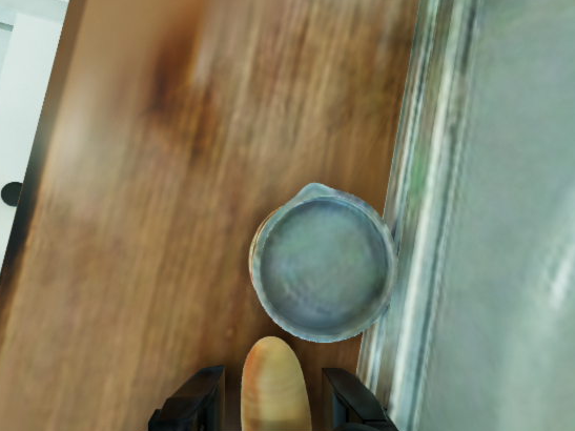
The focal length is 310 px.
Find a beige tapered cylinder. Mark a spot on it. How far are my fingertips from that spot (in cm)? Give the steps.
Where the fingertips would meet: at (274, 392), depth: about 15.3 cm
Beige tapered cylinder: at (268, 361), depth: about 13.7 cm
Forward = object depth - fingertip depth = 13.7 - 15.3 = -1.6 cm
Right of the fingertips: about -0.3 cm
Down from the fingertips: about -2.3 cm
Straight-line distance = sqrt(forward^2 + right^2 + down^2) = sqrt((-1.6)^2 + (-0.3)^2 + (-2.3)^2) = 2.8 cm
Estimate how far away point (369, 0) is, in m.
0.182
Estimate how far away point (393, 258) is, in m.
0.142
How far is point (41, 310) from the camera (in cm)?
14.8
